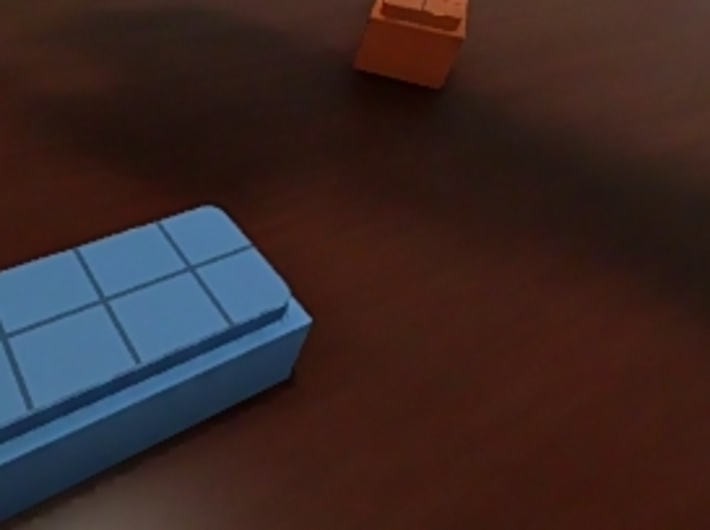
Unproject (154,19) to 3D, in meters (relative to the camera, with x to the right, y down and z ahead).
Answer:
(-0.083, -0.100, 0.194)

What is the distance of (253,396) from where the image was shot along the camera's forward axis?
0.328ft

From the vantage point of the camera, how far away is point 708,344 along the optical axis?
15.2 cm

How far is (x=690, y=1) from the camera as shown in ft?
1.146

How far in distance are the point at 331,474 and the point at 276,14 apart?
19.6 cm

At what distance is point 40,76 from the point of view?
148 mm

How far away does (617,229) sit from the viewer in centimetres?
17.5

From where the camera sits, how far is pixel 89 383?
0.065m

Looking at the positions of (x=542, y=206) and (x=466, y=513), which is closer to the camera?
(x=466, y=513)

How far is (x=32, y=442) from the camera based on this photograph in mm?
61

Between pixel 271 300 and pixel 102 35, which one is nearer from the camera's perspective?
pixel 271 300

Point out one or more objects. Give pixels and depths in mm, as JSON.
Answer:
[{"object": "orange long brick", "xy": [435, 6], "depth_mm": 198}]

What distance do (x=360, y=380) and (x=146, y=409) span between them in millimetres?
48

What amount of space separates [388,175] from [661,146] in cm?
10.2

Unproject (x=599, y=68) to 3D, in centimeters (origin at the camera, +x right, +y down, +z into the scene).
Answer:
(8.6, -8.0, 25.5)

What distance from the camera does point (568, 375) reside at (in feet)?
0.429

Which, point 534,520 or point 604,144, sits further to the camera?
point 604,144

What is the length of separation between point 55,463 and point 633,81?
10.00 inches
